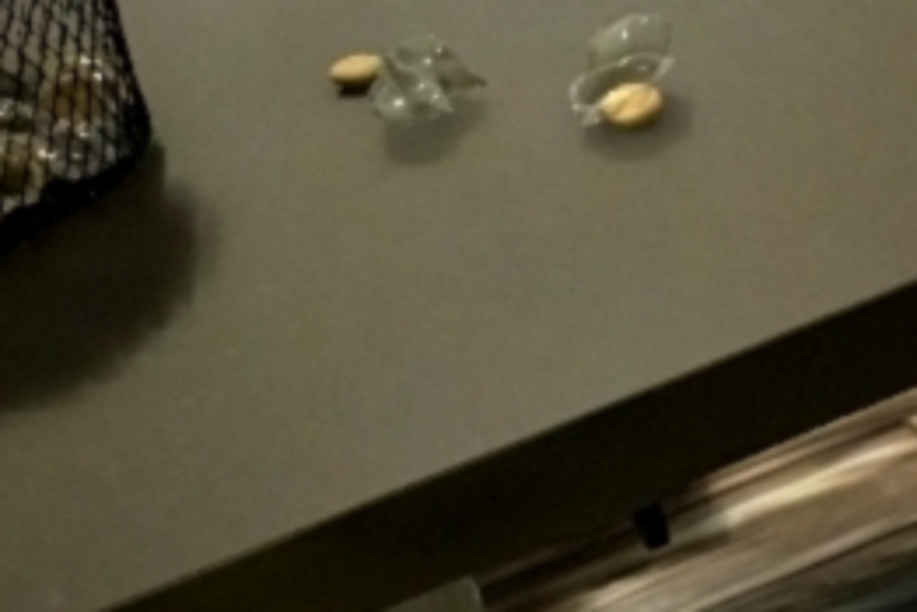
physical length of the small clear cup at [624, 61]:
0.050 m
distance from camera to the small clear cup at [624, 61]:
0.482 m
